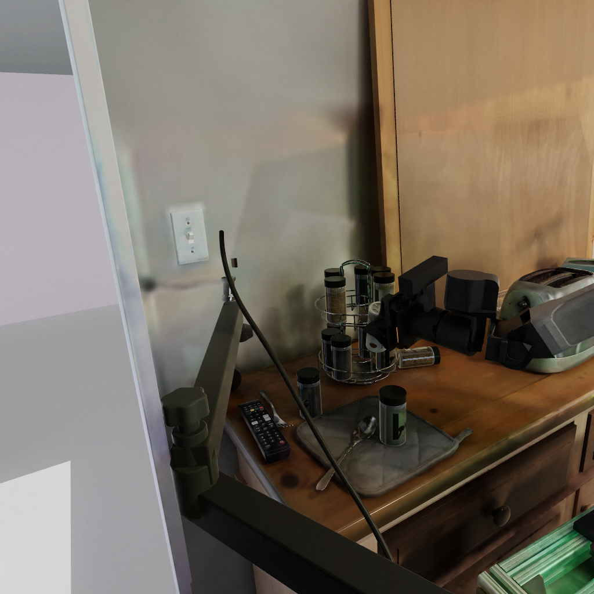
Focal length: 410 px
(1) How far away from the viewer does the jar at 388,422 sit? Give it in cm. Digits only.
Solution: 65.6
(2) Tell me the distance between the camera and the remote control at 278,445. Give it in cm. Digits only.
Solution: 66.9
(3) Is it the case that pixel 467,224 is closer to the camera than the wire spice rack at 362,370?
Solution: No
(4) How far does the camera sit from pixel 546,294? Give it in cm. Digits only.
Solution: 84.3
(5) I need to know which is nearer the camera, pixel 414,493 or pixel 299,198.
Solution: pixel 414,493
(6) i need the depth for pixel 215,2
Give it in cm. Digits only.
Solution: 75.4
